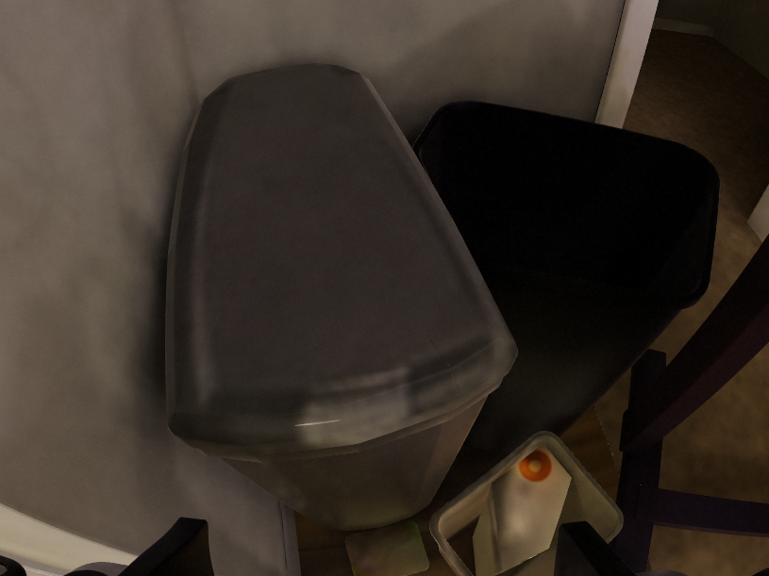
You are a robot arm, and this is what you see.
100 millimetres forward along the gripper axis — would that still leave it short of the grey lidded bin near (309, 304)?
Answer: yep
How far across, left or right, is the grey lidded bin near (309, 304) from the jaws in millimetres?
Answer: 53 millimetres to the left
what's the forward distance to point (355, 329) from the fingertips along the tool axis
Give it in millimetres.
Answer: 176 millimetres
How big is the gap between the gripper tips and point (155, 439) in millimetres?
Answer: 283 millimetres
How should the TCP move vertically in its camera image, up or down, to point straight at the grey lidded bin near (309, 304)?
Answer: up
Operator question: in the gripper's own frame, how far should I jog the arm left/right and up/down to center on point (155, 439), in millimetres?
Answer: 184 millimetres to the left, 40 millimetres down
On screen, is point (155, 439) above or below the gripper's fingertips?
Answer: above
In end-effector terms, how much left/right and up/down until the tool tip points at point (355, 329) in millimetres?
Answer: 22 millimetres to the left, 54 millimetres up
